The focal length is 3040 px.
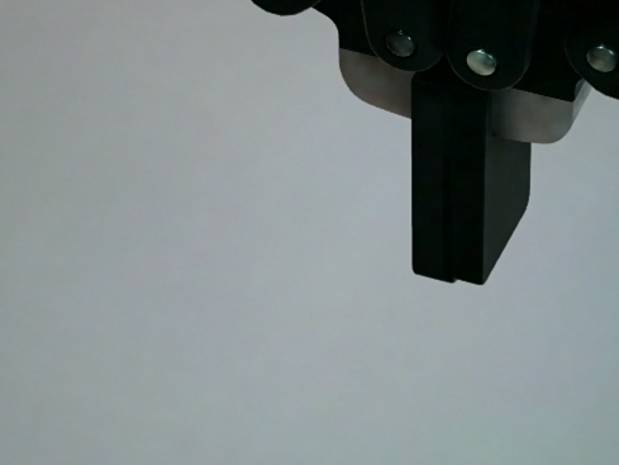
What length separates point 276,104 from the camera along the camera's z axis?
2.988ft

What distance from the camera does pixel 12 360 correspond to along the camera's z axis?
839 mm

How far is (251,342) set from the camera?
2.756ft

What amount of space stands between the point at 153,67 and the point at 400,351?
0.468 ft

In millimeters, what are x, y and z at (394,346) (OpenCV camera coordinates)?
(23, 31, 837)

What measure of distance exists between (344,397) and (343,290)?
0.041 m

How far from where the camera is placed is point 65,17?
945 mm

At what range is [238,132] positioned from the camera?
2.962ft

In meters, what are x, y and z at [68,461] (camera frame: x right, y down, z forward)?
(-0.064, 0.061, 0.811)

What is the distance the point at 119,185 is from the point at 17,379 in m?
0.080

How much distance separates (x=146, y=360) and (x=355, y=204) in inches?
3.28

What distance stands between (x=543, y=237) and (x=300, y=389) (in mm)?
89

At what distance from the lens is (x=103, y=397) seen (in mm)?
828

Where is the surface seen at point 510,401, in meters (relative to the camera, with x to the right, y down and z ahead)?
(0.054, 0.045, 0.820)

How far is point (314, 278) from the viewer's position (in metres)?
0.857

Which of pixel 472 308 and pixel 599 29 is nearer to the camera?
pixel 599 29

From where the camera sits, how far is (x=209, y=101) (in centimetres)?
91.3

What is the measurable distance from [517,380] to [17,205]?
0.527 ft

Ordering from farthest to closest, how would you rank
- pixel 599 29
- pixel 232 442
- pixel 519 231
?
1. pixel 519 231
2. pixel 232 442
3. pixel 599 29

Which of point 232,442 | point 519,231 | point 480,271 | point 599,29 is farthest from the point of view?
point 519,231

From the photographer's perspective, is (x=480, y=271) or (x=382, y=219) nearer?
(x=480, y=271)

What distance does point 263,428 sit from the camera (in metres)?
0.817

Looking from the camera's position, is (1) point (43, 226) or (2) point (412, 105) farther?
(1) point (43, 226)
